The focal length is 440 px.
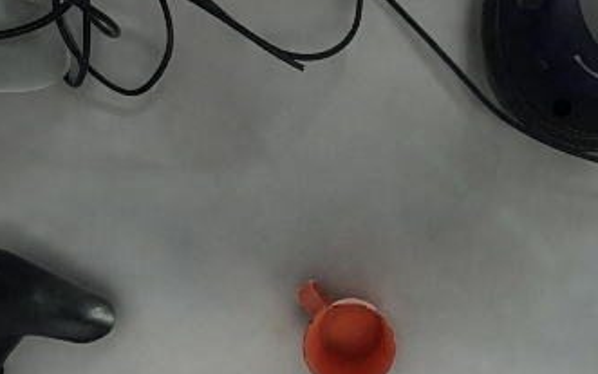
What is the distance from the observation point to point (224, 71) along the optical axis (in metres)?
0.320

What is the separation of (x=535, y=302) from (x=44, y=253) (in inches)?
13.59

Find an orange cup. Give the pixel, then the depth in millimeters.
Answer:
(349,331), 297 millimeters

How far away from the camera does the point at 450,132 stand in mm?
294

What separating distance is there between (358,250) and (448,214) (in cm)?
6.7

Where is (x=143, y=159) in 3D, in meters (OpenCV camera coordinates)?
(-0.097, -0.012, 0.327)

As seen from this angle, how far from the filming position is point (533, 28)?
10.55 inches

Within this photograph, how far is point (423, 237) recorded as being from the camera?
0.963 ft

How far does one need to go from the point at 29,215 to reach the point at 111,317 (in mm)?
92

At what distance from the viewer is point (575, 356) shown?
0.271m

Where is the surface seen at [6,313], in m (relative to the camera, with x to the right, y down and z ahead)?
(-0.169, 0.081, 0.286)

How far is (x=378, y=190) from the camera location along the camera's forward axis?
30.0 cm

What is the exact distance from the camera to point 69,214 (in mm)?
335

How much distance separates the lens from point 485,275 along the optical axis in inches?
11.23

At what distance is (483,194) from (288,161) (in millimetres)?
134
